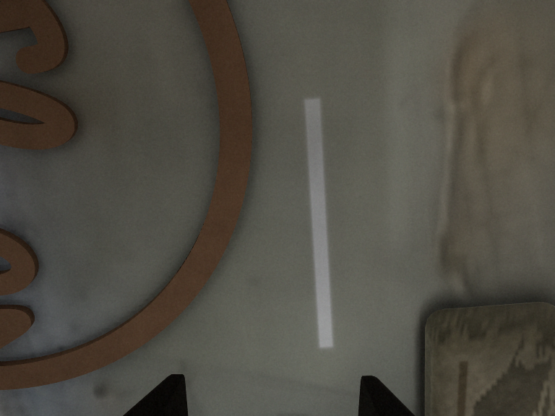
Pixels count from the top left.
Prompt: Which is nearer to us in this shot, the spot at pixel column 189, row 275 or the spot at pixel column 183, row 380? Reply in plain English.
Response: The closer one is the spot at pixel column 183, row 380.

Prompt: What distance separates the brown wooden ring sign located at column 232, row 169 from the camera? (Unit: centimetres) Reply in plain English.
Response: 16.2 cm.

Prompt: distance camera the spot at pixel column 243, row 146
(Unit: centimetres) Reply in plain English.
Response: Looks like 16.0 cm.

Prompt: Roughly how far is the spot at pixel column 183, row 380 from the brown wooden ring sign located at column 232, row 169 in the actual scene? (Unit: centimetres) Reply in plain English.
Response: About 7.2 cm, straight-line.

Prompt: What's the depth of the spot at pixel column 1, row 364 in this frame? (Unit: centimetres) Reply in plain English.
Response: It's roughly 18.4 cm from the lens.

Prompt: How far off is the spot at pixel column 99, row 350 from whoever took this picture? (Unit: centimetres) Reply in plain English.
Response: Close to 18.2 cm.

